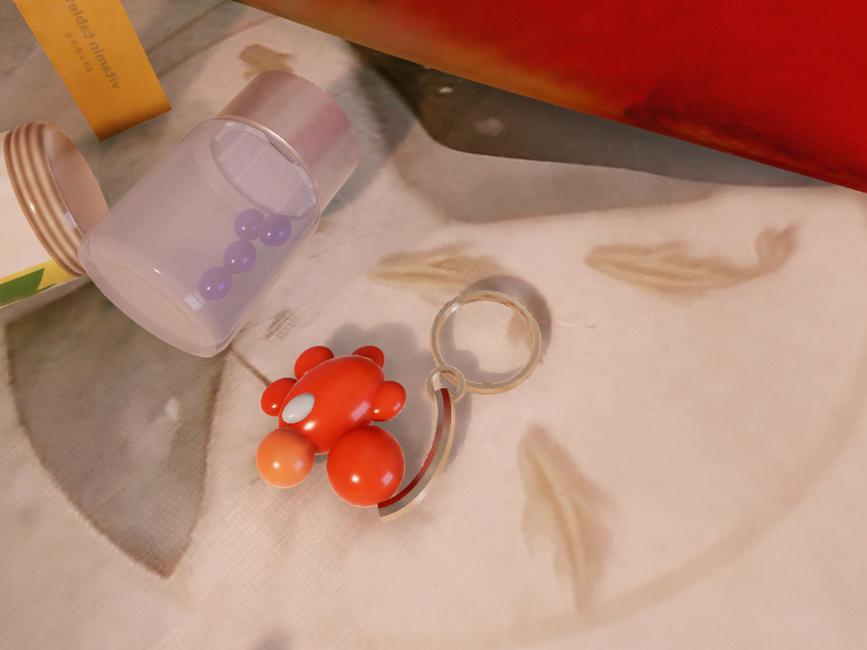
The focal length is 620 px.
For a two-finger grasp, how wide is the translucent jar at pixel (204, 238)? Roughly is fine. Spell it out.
four centimetres
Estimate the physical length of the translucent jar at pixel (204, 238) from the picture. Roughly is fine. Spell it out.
six centimetres
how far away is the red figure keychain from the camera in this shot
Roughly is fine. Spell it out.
thirteen centimetres
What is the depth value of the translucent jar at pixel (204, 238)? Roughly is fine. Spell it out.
thirteen centimetres
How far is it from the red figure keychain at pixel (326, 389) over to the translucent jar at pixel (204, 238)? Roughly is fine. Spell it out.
four centimetres
